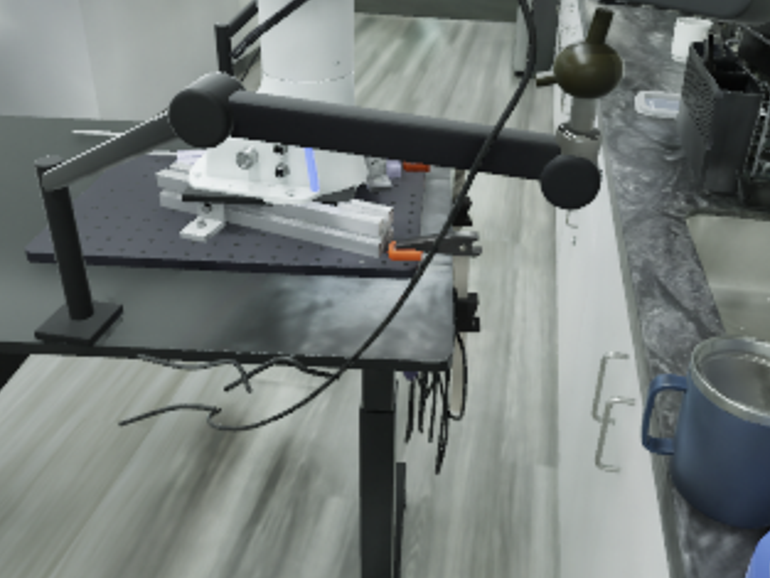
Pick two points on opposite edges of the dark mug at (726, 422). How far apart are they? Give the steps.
Actual span ≈ 13.4 cm
Edge pixels: (694, 509), (758, 339)
Apparent span = sqrt((758 - 694)^2 + (509 - 339)^2) = 182 px
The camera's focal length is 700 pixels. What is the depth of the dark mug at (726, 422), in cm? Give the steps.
Distance from the camera = focal length * actual span / apparent span = 700 * 13.4 / 182 = 51.5 cm
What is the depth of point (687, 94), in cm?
113.3
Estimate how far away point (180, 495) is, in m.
1.566
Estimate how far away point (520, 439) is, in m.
1.749
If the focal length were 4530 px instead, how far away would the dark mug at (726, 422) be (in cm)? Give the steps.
Distance from the camera = focal length * actual span / apparent span = 4530 * 13.4 / 182 = 333.5 cm
